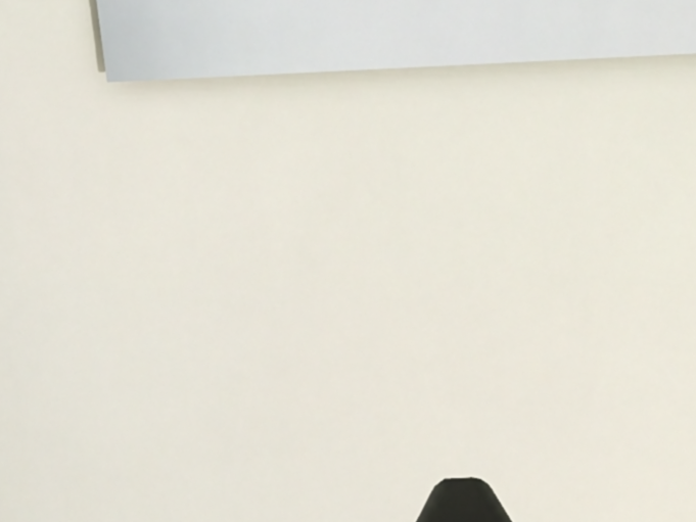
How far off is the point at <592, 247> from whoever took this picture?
31 cm
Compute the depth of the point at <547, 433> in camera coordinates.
33 cm
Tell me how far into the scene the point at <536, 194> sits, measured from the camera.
31 cm
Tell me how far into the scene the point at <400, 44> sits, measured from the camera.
29 cm
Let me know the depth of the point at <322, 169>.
31 cm
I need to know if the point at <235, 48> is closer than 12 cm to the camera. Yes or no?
No
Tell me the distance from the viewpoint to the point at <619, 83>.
30 cm
